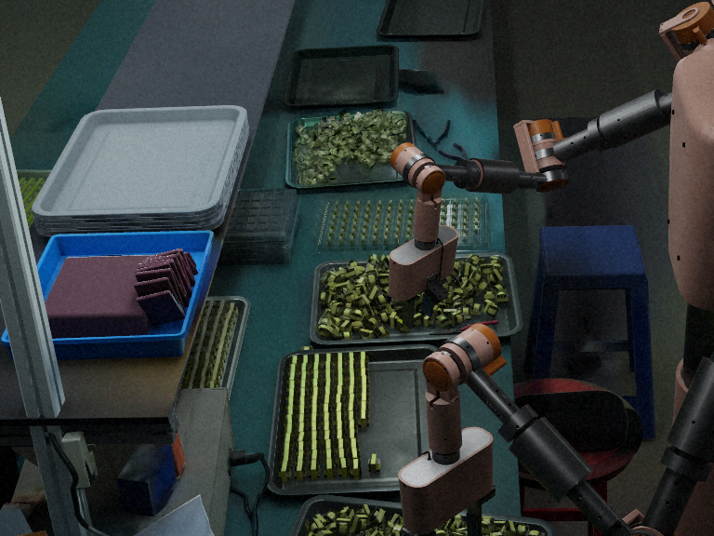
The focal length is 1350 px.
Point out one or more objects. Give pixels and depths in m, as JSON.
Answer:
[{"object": "component rows", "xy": [293, 411], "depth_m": 2.268}]

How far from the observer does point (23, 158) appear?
324.4 cm

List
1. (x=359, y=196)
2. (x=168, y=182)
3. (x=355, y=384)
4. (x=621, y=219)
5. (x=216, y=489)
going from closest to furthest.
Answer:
(x=216, y=489), (x=168, y=182), (x=355, y=384), (x=359, y=196), (x=621, y=219)

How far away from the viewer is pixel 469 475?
1762 mm

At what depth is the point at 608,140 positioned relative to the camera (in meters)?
2.40

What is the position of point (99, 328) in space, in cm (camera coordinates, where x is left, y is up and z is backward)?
(34.5, -8.2, -181.4)

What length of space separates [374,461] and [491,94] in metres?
1.49

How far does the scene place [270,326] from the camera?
2538 millimetres

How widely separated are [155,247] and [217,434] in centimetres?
29.5

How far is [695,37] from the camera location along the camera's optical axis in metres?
2.23

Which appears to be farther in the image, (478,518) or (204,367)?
(204,367)

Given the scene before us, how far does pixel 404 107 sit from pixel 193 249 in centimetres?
143.5

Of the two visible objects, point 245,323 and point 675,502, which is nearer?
point 675,502

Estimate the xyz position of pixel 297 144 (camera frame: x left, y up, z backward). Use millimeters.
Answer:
(138, 289, -3168)

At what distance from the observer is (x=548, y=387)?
2.77 meters

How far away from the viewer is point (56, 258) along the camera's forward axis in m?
2.01

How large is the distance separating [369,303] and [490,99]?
3.386 ft

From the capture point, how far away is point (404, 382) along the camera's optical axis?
2350mm
